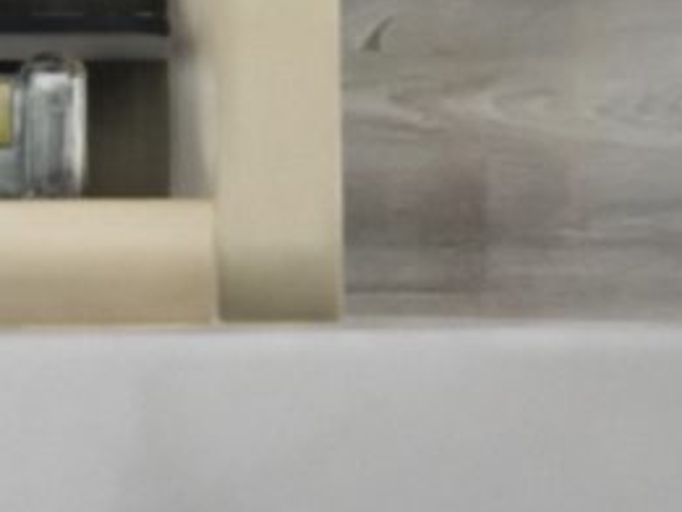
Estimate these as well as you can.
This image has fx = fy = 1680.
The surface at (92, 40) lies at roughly 21 centimetres from the camera.
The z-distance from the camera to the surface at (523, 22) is 99 centimetres.
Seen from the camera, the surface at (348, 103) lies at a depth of 97 centimetres.
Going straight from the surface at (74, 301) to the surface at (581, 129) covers 85 centimetres.
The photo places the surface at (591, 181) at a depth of 99 centimetres.
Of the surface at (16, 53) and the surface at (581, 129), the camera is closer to the surface at (16, 53).
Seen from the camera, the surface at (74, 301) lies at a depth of 16 centimetres.
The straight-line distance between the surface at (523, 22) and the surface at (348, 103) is 11 centimetres.
